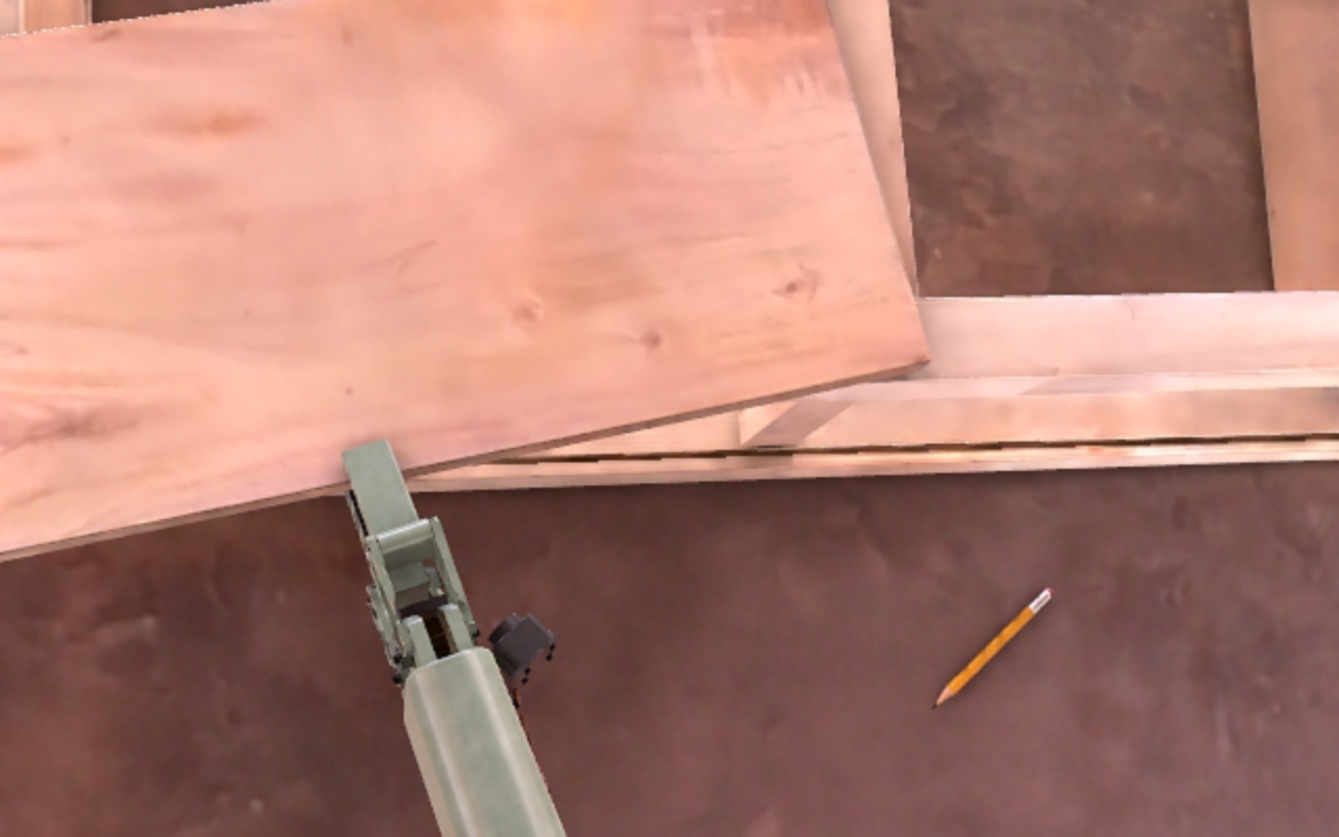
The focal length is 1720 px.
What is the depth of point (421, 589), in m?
0.82
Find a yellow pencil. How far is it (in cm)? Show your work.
Location: (996, 643)
Edges: (932, 709), (1051, 590)
Apparent size = √((1051 - 932)² + (709 - 590)²) = 168 px
Actual size ≈ 12.3 cm
Distance from the camera = focal length × actual size / apparent size = 1720 × 12.3 / 168 = 125.9 cm
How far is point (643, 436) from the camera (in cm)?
113.8
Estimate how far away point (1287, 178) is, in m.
1.28
